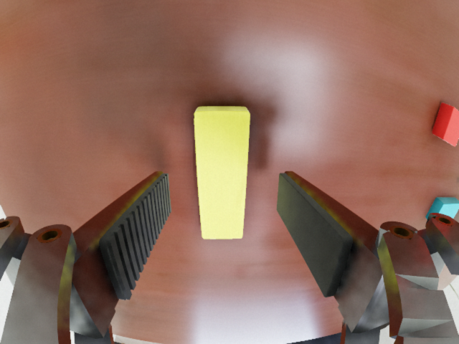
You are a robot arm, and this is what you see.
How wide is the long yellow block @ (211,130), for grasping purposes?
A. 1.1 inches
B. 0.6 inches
A
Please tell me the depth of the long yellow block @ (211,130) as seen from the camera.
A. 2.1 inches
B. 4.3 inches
B
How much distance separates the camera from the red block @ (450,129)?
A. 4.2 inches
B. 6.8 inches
A
